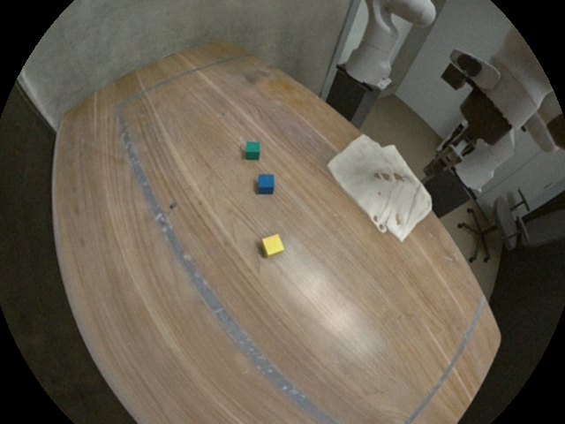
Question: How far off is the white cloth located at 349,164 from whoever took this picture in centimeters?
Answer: 39.6

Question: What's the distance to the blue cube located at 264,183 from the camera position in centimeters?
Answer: 32.5

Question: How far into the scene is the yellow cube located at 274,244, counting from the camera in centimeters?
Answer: 28.7

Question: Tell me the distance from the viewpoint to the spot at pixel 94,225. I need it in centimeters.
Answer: 26.9

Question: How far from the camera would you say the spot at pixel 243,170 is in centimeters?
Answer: 36.0

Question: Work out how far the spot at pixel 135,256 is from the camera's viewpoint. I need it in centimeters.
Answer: 26.6

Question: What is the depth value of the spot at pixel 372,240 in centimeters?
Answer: 33.9

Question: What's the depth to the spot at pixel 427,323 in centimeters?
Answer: 28.5

